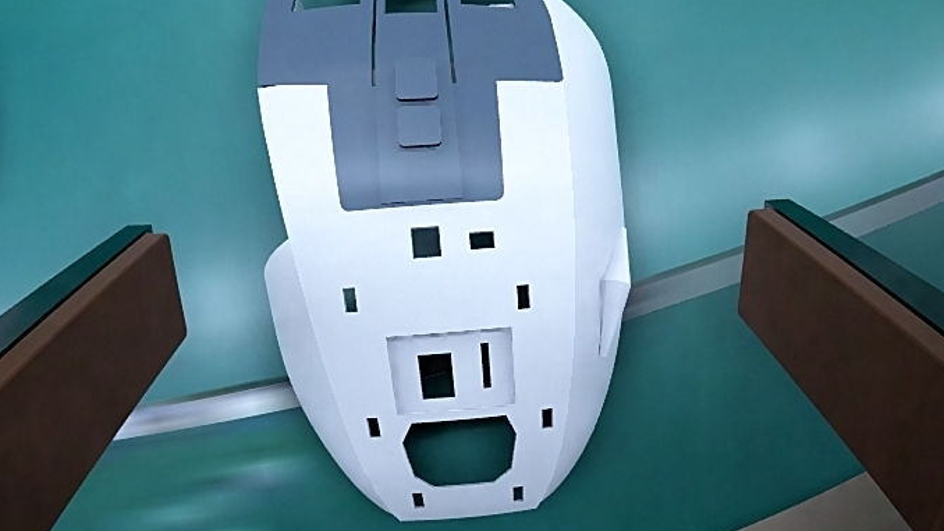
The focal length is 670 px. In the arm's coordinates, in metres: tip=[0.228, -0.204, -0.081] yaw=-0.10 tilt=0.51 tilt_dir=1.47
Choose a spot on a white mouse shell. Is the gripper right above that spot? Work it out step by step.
White mouse shell: at (520, 174)
Spot straight below the gripper: (461, 287)
Gap right in the picture ≈ 0.009 m
Gap up in the picture ≈ 0.016 m
Picture right, in the arm's axes = (cos(yaw), sin(yaw)) = (cos(-0.10), sin(-0.10)) = (0.995, -0.100)
Picture up, in the arm's axes = (-sin(yaw), cos(yaw)) = (0.100, 0.995)
Move = gap right × picture right + gap up × picture up = 0.009 × (0.995, -0.100) + 0.016 × (0.100, 0.995) = (0.011, 0.015) m
Goal = tip + move = (0.228, -0.204) + (0.011, 0.015) = (0.239, -0.189) m
Length of the move = √(0.011² + 0.015²) = 0.019 m
Lined up (within 0.02 m)? 0.019 < 0.02, so yes
